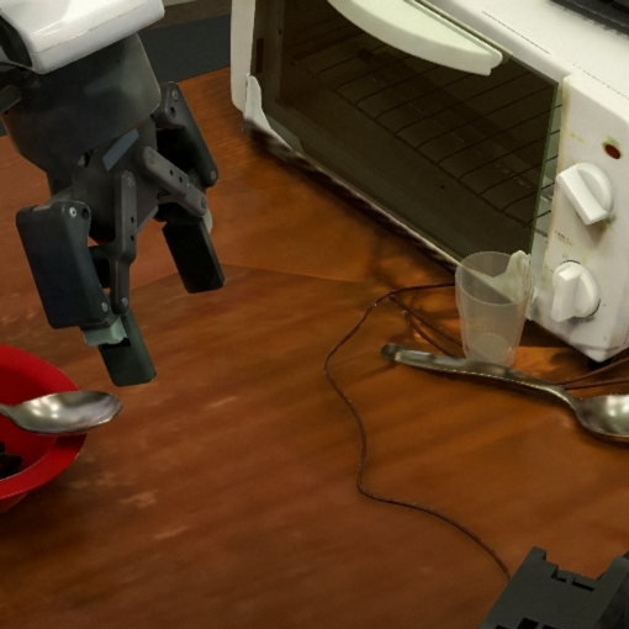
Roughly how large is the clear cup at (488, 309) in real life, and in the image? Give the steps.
Real size ≈ 7.0 cm
Edges: (478, 361), (500, 252)
Apparent size = √((500 − 478)² + (361 − 252)²) = 111 px
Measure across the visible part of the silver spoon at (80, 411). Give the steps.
Real size ≈ 6.6 cm
Edges: (11, 420), (123, 406)
Apparent size = √((123 − 11)² + (420 − 406)²) = 113 px
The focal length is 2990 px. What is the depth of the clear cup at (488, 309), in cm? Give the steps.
Distance from the camera = focal length × real size ÷ apparent size = 2990 × 7.0 ÷ 111 = 188.6 cm
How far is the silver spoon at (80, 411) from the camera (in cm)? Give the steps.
Distance from the camera = focal length × real size ÷ apparent size = 2990 × 6.6 ÷ 113 = 174.6 cm
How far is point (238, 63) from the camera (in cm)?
205.3
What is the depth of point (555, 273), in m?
1.871
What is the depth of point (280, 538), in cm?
176.0
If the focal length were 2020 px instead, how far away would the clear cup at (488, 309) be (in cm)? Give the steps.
Distance from the camera = focal length × real size ÷ apparent size = 2020 × 7.0 ÷ 111 = 127.4 cm
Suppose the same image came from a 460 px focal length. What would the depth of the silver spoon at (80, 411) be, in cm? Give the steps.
Distance from the camera = focal length × real size ÷ apparent size = 460 × 6.6 ÷ 113 = 26.9 cm
